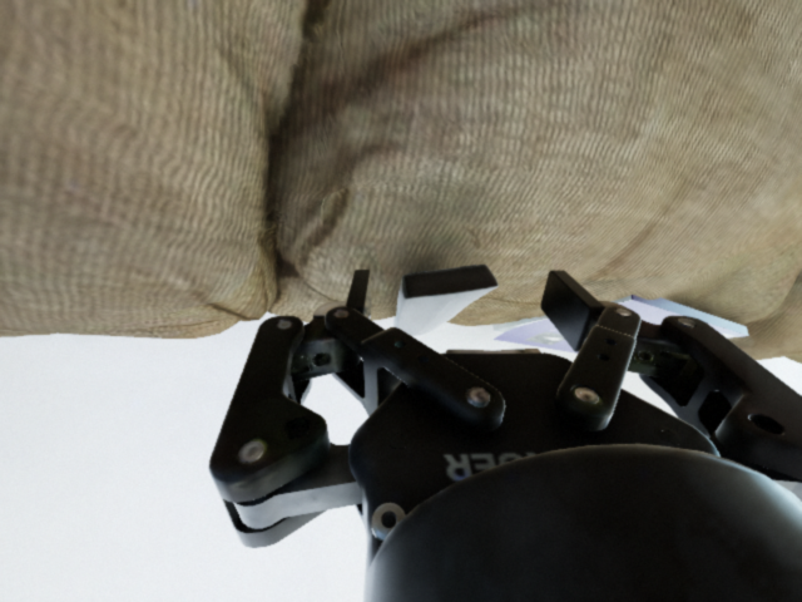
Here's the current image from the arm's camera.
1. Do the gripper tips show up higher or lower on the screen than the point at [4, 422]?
higher
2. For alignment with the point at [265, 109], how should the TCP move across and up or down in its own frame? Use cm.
9.2 to the left and 7.6 up
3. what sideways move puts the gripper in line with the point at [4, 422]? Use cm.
36.5 to the left
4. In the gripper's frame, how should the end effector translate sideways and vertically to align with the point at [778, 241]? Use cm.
30.6 to the right and 2.3 down
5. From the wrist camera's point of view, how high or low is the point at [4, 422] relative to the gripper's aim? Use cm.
15.4 down
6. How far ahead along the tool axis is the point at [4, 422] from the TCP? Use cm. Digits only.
4.5
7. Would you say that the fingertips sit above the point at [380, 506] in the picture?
yes
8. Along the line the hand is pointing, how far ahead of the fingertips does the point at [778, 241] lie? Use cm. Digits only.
11.1
